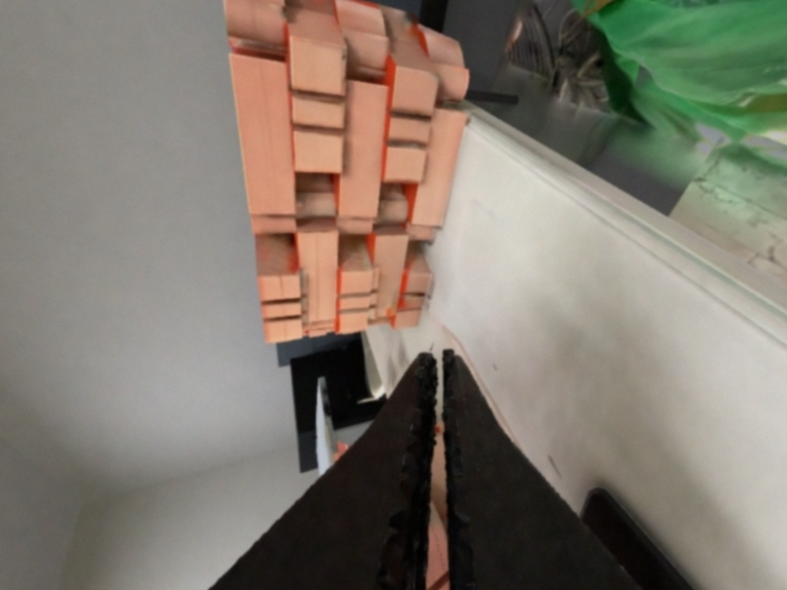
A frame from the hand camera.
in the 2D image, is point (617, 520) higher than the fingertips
no
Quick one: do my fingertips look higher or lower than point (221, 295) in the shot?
lower
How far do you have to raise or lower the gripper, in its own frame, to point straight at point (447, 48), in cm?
9.4 cm up
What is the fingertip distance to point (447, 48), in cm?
34.8 cm
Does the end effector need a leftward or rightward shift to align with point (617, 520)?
right
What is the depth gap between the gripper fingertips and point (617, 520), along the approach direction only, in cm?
5.3 cm
